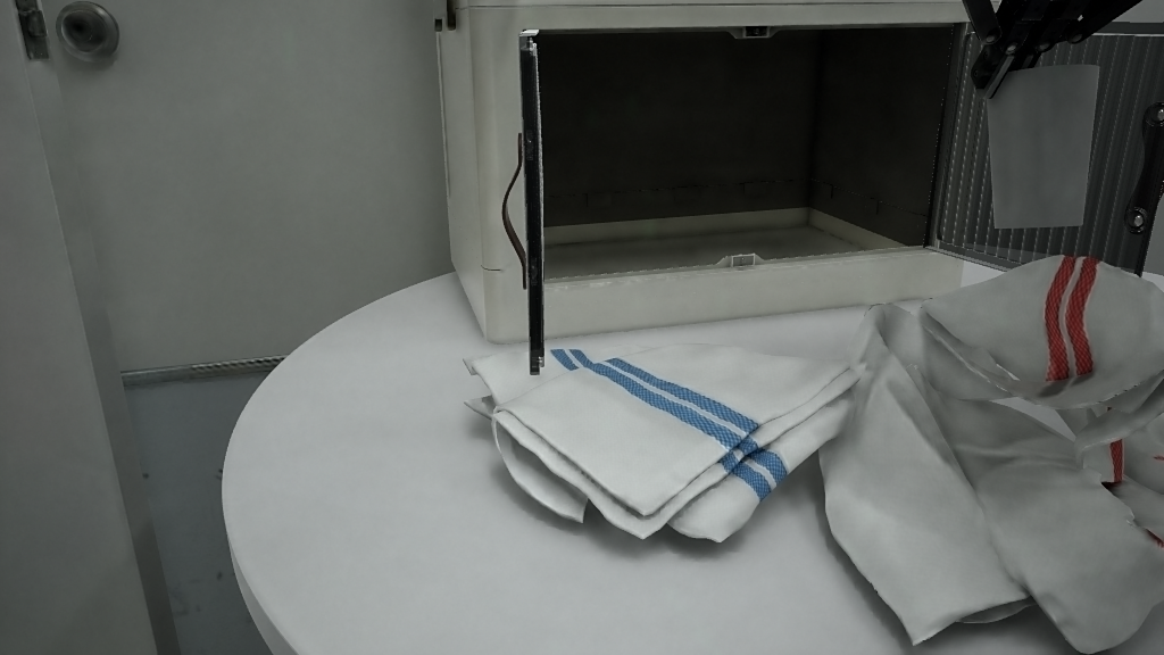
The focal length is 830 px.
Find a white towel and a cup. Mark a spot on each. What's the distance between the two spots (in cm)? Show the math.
White towel: pixel (637, 446), depth ≈ 43.7 cm
Cup: pixel (1049, 158), depth ≈ 52.4 cm
Difference across the image ≈ 31.7 cm
Depth difference = 52.4 - 43.7 = 8.7 cm
Straight-line distance = √(difference across the image² + depth difference²) = √(31.7² + 8.7²) = 32.9 cm
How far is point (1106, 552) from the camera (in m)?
0.35
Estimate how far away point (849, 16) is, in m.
0.69
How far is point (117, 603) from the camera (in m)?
0.81
